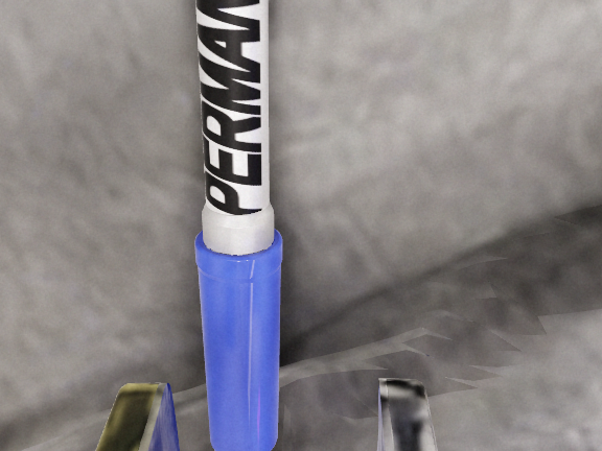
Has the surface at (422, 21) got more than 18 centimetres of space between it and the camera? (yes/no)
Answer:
No.
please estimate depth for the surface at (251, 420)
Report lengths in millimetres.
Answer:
132 millimetres.
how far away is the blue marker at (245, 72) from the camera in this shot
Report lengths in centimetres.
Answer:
10.4 centimetres.
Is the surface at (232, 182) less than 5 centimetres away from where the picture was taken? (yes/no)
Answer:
No.
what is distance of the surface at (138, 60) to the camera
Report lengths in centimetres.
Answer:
11.3 centimetres.
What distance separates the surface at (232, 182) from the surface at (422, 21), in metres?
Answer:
0.039 metres.
